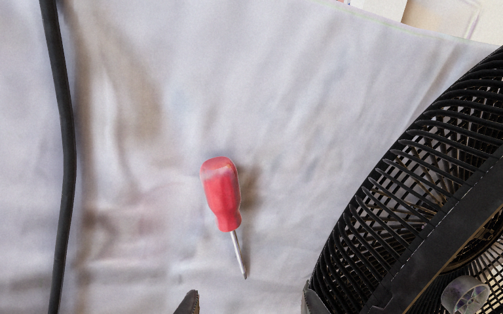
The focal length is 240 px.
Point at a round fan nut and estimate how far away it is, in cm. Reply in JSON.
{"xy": [468, 287], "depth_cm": 27.2}
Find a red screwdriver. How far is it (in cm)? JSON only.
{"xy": [226, 209], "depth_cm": 14.9}
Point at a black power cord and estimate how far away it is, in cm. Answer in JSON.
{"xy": [57, 69], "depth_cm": 10.8}
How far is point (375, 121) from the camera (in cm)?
19.0
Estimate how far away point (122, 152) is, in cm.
13.8
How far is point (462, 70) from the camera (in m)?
0.20
